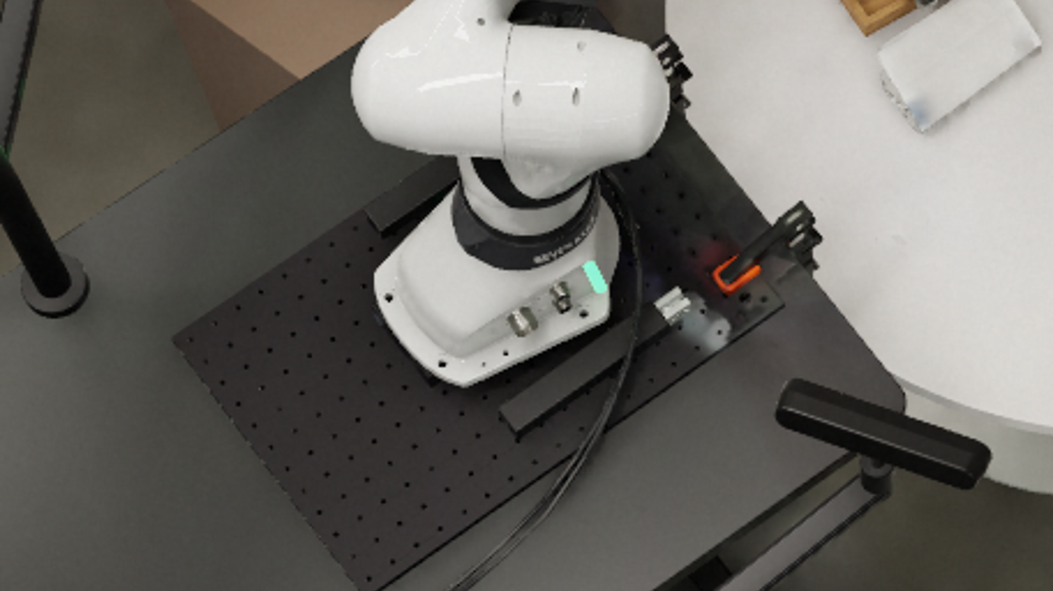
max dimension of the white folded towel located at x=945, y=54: 0.16 meters
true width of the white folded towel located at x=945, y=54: 0.09 meters
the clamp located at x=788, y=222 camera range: 3.35 meters
